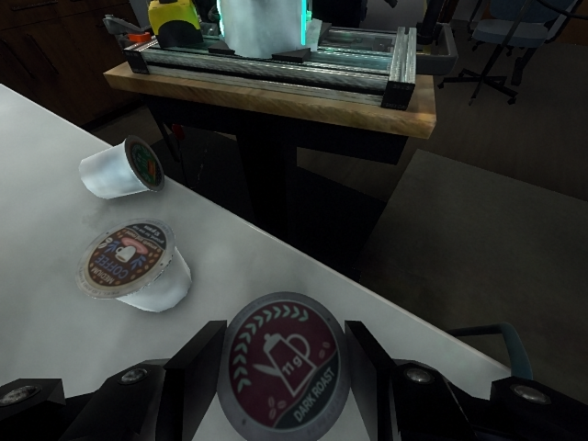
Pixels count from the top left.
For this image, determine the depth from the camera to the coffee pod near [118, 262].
0.124 m
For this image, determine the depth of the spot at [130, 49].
0.421 m
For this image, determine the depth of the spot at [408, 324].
0.147 m
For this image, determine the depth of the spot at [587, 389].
0.816 m
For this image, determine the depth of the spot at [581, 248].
1.157 m
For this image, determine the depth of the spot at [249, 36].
0.360 m
